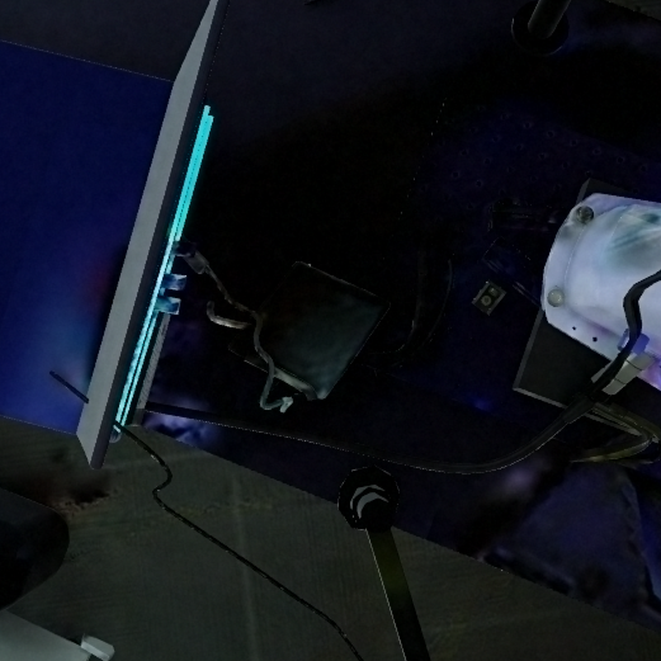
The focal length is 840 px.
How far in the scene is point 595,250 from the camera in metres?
0.756

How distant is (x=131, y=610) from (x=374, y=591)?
47.1cm

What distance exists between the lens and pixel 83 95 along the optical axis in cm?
79.3

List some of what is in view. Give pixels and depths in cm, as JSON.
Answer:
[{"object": "dark flat box", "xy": [336, 311], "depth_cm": 81.9}]

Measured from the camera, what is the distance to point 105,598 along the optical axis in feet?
5.264

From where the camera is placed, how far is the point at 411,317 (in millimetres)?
844

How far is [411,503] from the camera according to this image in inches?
32.84

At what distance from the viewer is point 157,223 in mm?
523

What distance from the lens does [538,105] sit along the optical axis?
2.909 ft

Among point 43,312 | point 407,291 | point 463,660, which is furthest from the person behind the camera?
point 463,660

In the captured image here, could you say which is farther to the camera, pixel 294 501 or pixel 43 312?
pixel 294 501

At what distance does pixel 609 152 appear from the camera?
86.7 cm

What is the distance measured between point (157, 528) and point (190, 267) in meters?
0.904

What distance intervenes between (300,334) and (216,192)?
181mm

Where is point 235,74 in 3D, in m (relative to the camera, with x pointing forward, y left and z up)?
(0.889, 0.101, 0.271)

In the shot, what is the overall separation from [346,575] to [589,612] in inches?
18.68

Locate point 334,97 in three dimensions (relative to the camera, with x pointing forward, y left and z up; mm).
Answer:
(887, -4, 246)

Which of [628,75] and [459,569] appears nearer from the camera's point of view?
[628,75]
